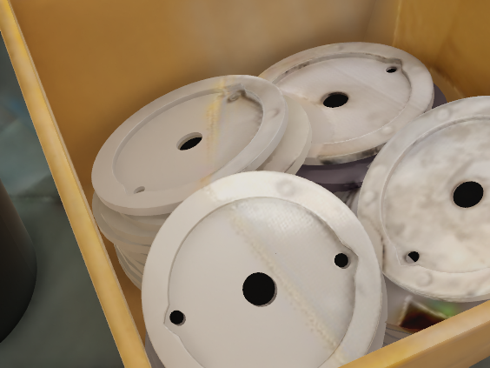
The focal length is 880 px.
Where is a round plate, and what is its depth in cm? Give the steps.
Pixel: (339, 320)
Edge pixels: (144, 269), (380, 269)
Span in pixels = 380 - 144 = 236 px
True span: about 8.9 cm
Distance = focal length * true span / span in pixels = 880 * 8.9 / 236 = 33.2 cm
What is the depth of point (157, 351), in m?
0.33
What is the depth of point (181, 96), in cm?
41.2
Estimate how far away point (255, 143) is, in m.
0.36
